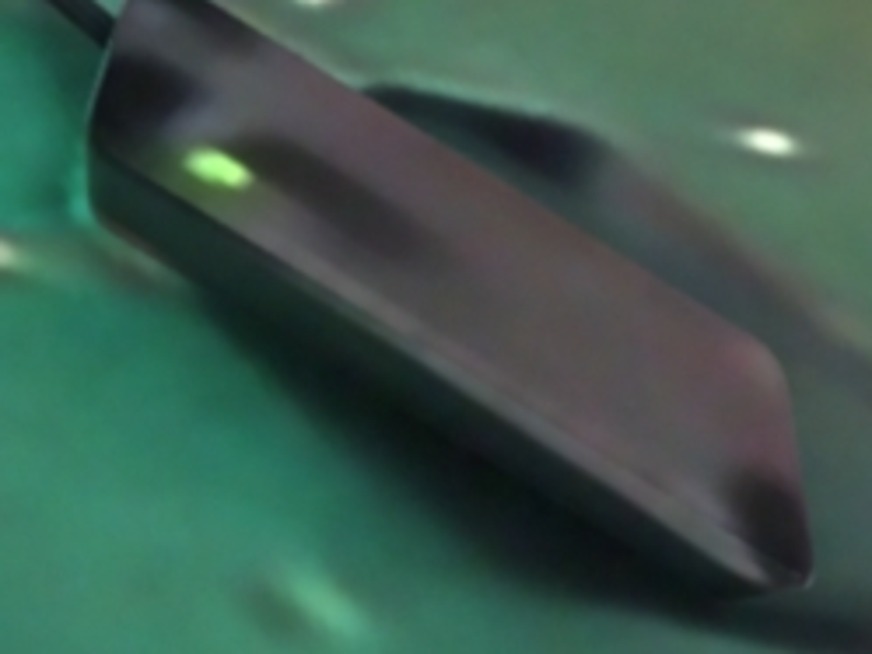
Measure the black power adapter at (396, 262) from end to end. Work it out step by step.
True span ≈ 14.3 cm
Opposite edges: (98, 78), (808, 517)
Span in pixels = √((808 − 98)² + (517 − 78)²) = 835 px
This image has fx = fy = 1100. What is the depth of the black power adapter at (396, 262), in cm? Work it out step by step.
Distance from the camera = focal length × true span ÷ span in pixels = 1100 × 14.3 ÷ 835 = 18.8 cm
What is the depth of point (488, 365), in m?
0.186
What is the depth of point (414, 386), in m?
0.197
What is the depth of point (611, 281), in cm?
20.1
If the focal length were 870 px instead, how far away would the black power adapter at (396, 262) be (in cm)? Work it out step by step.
Distance from the camera = focal length × true span ÷ span in pixels = 870 × 14.3 ÷ 835 = 14.9 cm
